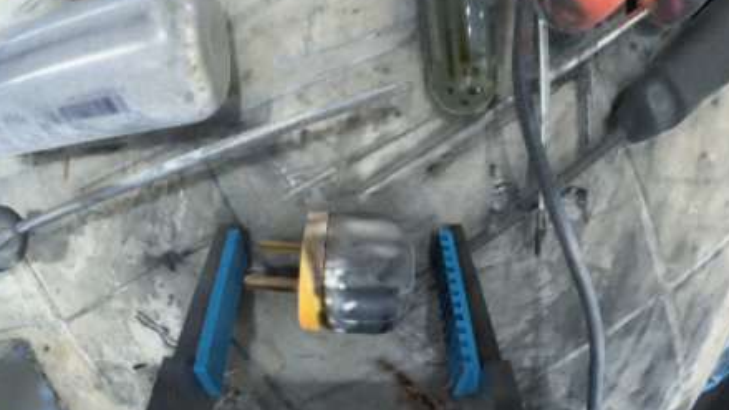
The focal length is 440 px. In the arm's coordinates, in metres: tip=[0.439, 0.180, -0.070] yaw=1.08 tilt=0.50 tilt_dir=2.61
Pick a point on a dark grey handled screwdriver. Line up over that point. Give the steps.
Dark grey handled screwdriver: at (695, 77)
Where the gripper would land: (340, 237)
Error right in the picture ≈ 0.117 m
Error up in the picture ≈ 0.058 m
Picture right, in the arm's axes = (cos(yaw), sin(yaw)) = (cos(1.08), sin(1.08)) = (0.471, 0.882)
Picture up, in the arm's axes = (-sin(yaw), cos(yaw)) = (-0.882, 0.471)
Move = error right × picture right + error up × picture up = 0.117 × (0.471, 0.882) + 0.058 × (-0.882, 0.471) = (0.004, 0.131) m
New position = tip + move = (0.439, 0.180) + (0.004, 0.131) = (0.443, 0.311) m
Distance to move = √(0.004² + 0.131²) = 0.131 m
Lined up to begin with (within 0.02 m)? 0.131 ≥ 0.02, so no
